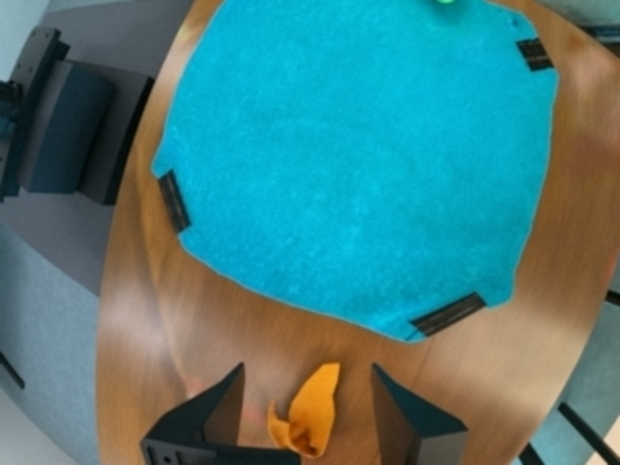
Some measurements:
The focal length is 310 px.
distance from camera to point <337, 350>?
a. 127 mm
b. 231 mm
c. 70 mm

b. 231 mm

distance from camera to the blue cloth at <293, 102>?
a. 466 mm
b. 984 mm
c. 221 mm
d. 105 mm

c. 221 mm

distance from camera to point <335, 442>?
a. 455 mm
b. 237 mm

b. 237 mm

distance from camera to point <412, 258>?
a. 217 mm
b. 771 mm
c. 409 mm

a. 217 mm

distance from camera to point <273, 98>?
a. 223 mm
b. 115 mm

a. 223 mm

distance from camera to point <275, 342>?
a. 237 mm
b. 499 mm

a. 237 mm

